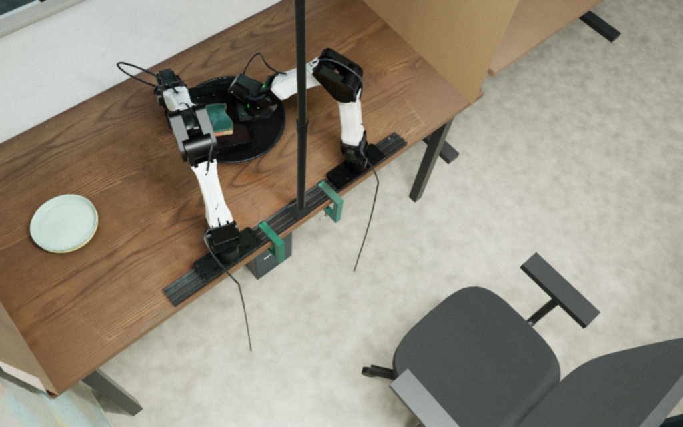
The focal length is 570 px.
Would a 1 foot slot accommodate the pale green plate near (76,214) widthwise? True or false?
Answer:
True
